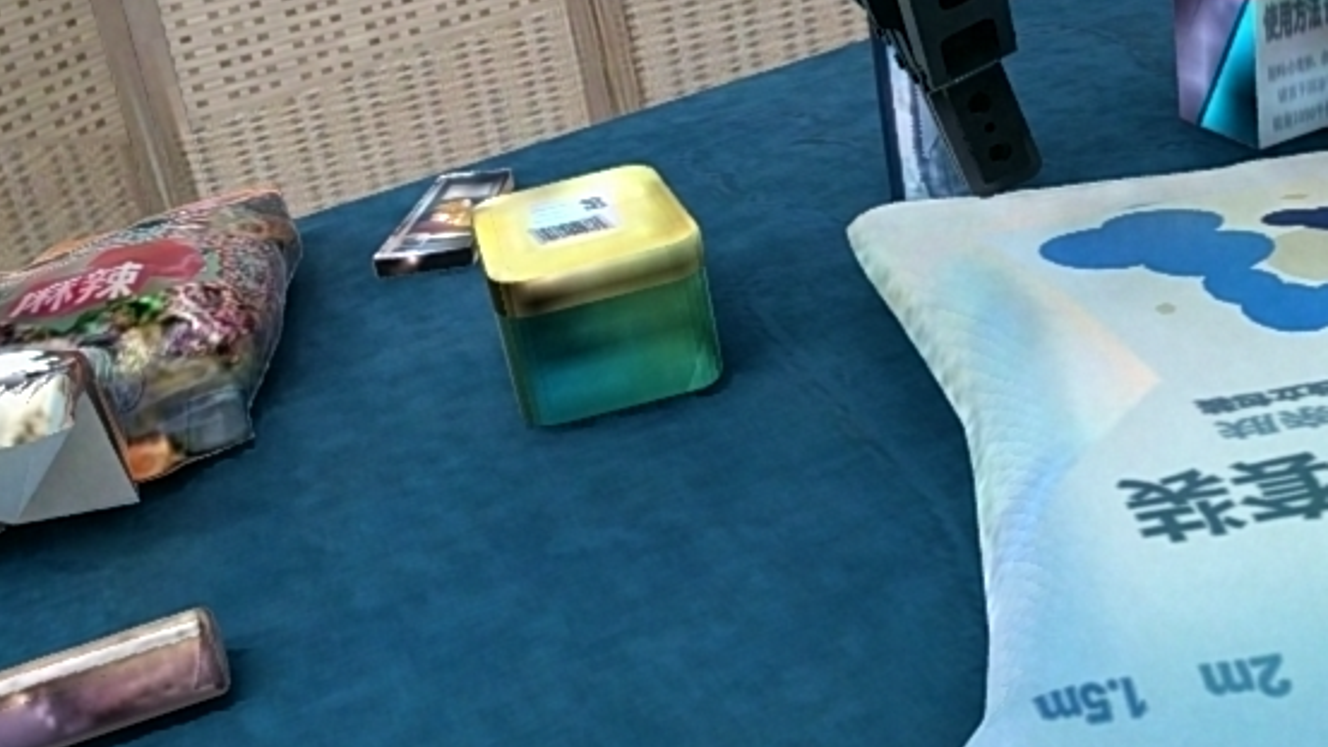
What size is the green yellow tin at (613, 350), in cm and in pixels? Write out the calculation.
Real span ~ 7.1 cm
Opposite edges: (509, 374), (715, 328)
Apparent span = sqrt((715 - 509)**2 + (374 - 328)**2) = 211 px
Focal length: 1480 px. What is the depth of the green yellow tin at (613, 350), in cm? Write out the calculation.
Distance = focal length * real span / apparent span = 1480 * 7.1 / 211 = 49.8 cm
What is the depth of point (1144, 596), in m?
0.319
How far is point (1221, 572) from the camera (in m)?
0.318
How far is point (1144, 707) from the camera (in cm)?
29.9
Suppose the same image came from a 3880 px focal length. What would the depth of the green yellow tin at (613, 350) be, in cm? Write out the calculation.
Distance = focal length * real span / apparent span = 3880 * 7.1 / 211 = 130.6 cm
